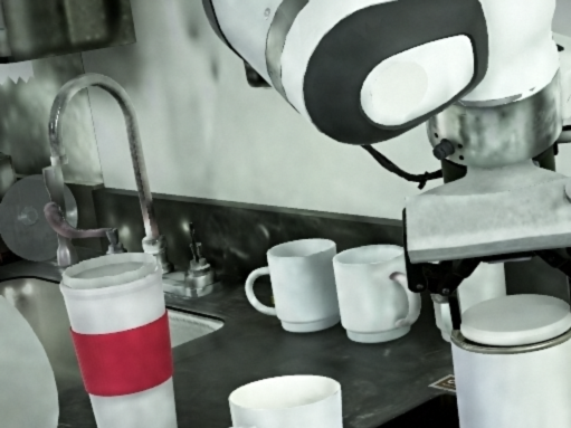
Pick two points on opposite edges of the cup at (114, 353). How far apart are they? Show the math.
Physical size ≈ 8.1 cm
Opposite edges: (77, 358), (170, 346)
Apparent size = sqrt((170 - 77)^2 + (358 - 346)^2) = 94 px
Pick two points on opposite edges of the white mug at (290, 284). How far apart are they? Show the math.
Physical size ≈ 10.9 cm
Opposite edges: (288, 241), (294, 331)
Apparent size = sqrt((294 - 288)^2 + (331 - 241)^2) = 90 px
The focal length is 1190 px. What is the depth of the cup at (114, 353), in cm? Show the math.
Depth = focal length * physical size / apparent size = 1190 * 8.1 / 94 = 102.5 cm
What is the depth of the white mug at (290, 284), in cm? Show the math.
Depth = focal length * physical size / apparent size = 1190 * 10.9 / 90 = 144.1 cm
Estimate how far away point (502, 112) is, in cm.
71.0
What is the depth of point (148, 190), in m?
1.607
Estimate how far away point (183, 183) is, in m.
1.693
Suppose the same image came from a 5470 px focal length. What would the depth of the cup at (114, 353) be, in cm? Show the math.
Depth = focal length * physical size / apparent size = 5470 * 8.1 / 94 = 471.4 cm
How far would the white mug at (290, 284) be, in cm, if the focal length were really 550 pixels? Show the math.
Depth = focal length * physical size / apparent size = 550 * 10.9 / 90 = 66.6 cm
